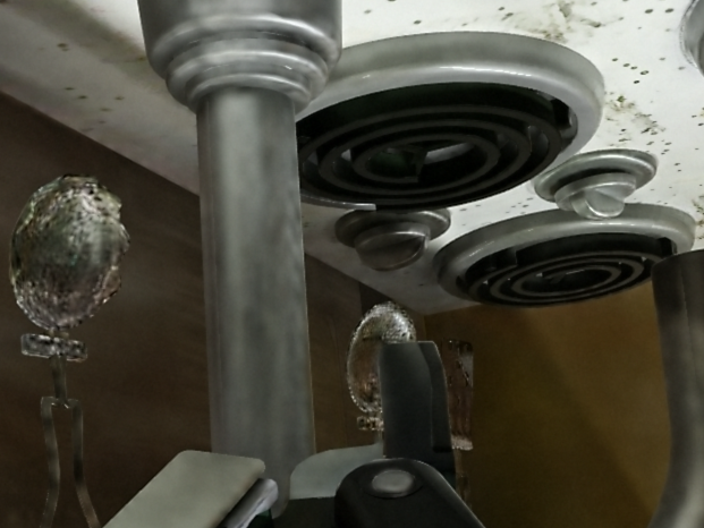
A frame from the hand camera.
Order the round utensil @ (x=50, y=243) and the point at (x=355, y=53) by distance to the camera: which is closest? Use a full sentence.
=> In this photo, of the round utensil @ (x=50, y=243) and the point at (x=355, y=53), the one closer to the camera is the round utensil @ (x=50, y=243).
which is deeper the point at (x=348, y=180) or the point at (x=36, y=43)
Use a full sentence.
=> From the camera's viewpoint, the farther of the point at (x=348, y=180) and the point at (x=36, y=43) is the point at (x=348, y=180).
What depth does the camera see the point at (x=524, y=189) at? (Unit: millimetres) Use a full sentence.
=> The range from the camera to the point at (x=524, y=189) is 534 mm.
